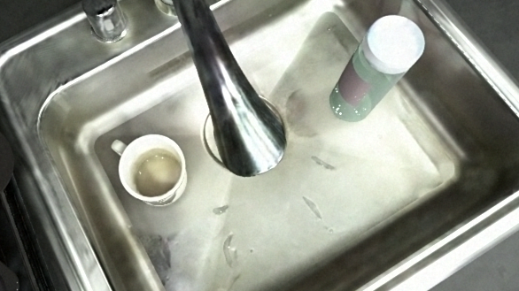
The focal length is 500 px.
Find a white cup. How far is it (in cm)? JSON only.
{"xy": [155, 178], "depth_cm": 68.4}
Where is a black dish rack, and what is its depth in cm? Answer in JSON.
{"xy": [16, 231], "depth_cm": 44.0}
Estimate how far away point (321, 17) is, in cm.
76.4
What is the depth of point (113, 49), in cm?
62.9
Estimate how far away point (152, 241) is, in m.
0.66
